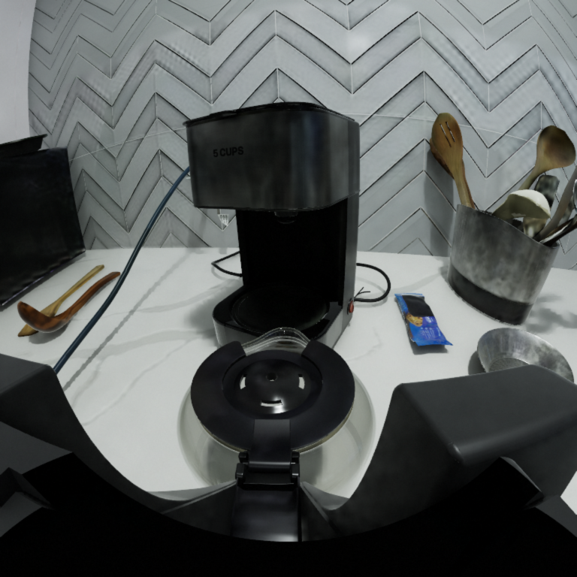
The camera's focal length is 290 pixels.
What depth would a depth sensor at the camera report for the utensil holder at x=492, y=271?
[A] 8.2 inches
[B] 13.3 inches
[B] 13.3 inches
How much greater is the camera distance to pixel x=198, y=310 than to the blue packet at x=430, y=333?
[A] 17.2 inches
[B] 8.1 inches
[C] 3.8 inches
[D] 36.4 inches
[C] 3.8 inches
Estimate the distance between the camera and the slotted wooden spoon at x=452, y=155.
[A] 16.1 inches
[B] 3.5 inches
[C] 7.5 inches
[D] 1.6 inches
[A] 16.1 inches
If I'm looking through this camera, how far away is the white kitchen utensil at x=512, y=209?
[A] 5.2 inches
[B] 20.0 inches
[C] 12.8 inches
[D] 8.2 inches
[C] 12.8 inches
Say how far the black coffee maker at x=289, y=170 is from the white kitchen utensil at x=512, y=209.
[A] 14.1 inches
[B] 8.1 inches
[A] 14.1 inches
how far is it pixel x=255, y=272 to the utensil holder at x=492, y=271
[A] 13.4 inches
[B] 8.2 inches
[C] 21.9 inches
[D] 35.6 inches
[A] 13.4 inches
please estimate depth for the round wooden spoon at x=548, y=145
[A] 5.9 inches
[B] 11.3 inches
[B] 11.3 inches
